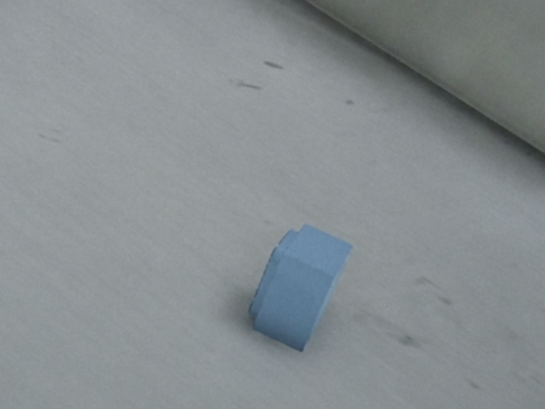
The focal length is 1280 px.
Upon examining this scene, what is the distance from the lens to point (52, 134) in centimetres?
26.7

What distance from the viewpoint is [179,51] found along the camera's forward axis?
34.8 cm

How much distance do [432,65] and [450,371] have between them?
0.187 meters

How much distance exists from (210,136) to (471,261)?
0.219 feet

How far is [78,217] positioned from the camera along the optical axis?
237mm

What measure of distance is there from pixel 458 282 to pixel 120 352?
9.7 cm

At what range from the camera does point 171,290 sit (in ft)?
0.738

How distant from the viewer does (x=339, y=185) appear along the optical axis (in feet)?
0.986

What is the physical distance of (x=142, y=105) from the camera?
0.987 ft

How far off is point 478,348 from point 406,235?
0.046 metres

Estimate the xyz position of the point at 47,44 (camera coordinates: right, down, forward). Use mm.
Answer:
(-55, -39, 315)

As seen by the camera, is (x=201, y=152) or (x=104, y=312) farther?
(x=201, y=152)

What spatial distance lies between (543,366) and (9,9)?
0.165m

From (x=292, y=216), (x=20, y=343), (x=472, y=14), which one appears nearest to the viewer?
(x=20, y=343)

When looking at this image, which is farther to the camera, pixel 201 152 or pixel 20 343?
pixel 201 152

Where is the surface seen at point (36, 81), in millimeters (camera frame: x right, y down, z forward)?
(-53, -28, 291)

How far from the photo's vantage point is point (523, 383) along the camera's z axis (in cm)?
24.1

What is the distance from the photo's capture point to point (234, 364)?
210 millimetres

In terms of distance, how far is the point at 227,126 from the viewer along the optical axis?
30.9cm

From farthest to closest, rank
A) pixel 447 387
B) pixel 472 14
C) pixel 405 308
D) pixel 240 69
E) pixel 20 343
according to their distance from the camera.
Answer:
pixel 472 14 > pixel 240 69 > pixel 405 308 > pixel 447 387 > pixel 20 343

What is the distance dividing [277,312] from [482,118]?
7.58 inches

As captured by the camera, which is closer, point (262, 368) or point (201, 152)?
point (262, 368)

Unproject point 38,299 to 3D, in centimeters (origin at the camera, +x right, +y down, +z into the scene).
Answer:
(-3.8, 1.5, 20.6)
